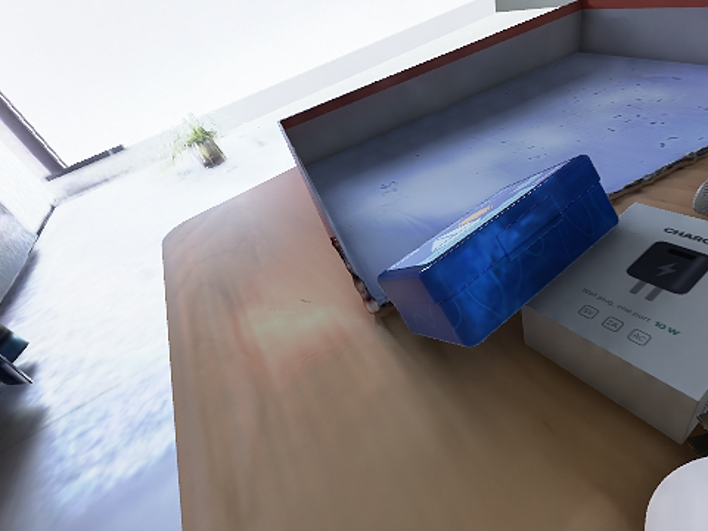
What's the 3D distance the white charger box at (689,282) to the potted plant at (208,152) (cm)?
193.1cm
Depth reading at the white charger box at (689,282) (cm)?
10.9cm
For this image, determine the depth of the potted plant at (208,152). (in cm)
181.4cm
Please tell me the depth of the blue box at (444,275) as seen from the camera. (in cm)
11.5cm
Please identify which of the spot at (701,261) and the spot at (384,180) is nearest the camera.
the spot at (701,261)
